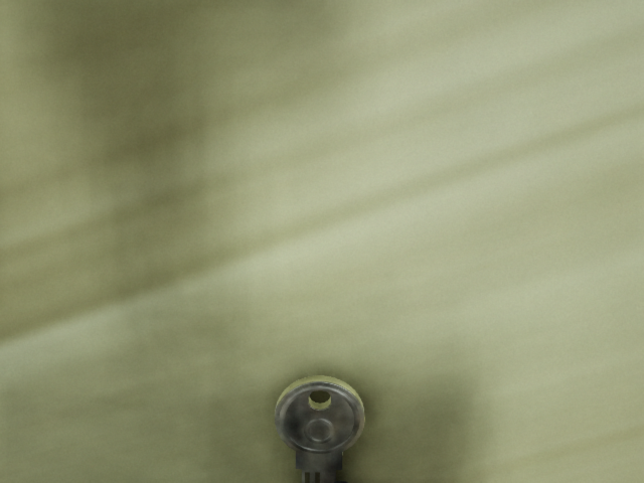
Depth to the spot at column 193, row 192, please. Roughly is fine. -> 9 centimeters
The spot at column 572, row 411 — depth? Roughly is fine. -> 10 centimeters
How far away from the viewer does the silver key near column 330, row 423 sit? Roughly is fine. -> 10 centimeters
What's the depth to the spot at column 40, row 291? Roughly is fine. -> 9 centimeters
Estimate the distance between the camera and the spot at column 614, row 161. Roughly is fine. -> 8 centimeters
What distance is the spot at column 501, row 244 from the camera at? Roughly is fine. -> 9 centimeters
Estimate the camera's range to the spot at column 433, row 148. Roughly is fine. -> 8 centimeters
